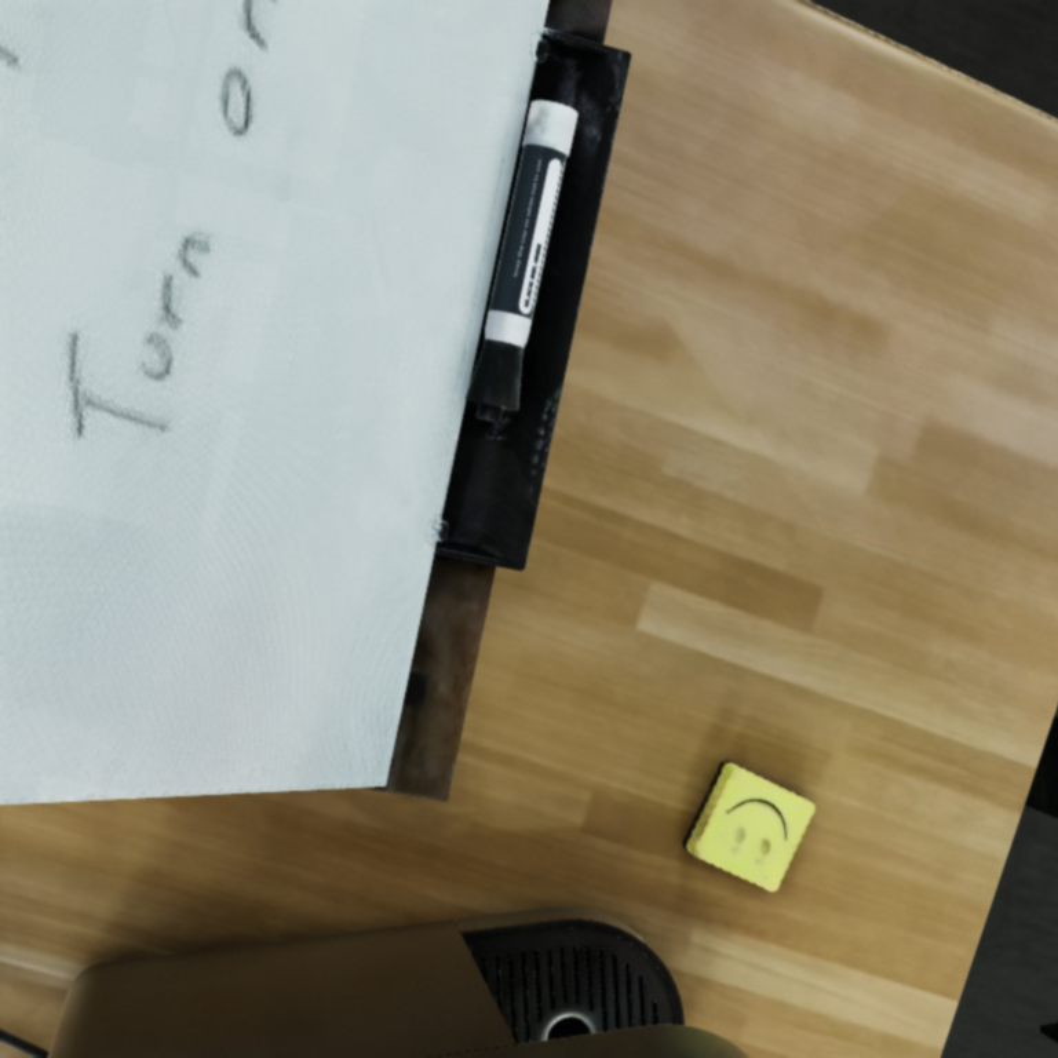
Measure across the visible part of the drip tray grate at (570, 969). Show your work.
Physical span ≈ 4.6 cm
Edge pixels: (565, 927), (577, 1017)
Span in the image = √((577 - 565)² + (1017 - 927)²) = 91 px
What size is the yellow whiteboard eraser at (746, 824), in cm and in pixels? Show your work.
Physical span ≈ 5.5 cm
Edge pixels: (701, 803), (796, 848)
Span in the image = √((796 - 701)² + (848 - 803)²) = 105 px
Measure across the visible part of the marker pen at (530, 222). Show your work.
Physical span ≈ 9.2 cm
Edge pixels: (506, 342), (555, 102)
Span in the image = √((555 - 506)² + (342 - 102)²) = 245 px
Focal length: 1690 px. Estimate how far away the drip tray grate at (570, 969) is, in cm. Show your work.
Distance = focal length · physical span / span in the image = 1690 · 4.6 / 91 = 85.4 cm
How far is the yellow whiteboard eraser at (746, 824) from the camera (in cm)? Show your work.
Distance = focal length · physical span / span in the image = 1690 · 5.5 / 105 = 88.5 cm
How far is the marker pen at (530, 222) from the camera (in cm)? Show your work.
Distance = focal length · physical span / span in the image = 1690 · 9.2 / 245 = 63.5 cm
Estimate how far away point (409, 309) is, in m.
0.596
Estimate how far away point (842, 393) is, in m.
0.897
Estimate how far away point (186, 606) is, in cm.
52.1
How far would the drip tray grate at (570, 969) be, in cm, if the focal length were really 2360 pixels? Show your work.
Distance = focal length · physical span / span in the image = 2360 · 4.6 / 91 = 119.3 cm
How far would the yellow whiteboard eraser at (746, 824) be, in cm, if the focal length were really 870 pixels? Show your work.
Distance = focal length · physical span / span in the image = 870 · 5.5 / 105 = 45.6 cm
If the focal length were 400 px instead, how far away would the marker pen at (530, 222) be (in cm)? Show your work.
Distance = focal length · physical span / span in the image = 400 · 9.2 / 245 = 15.0 cm
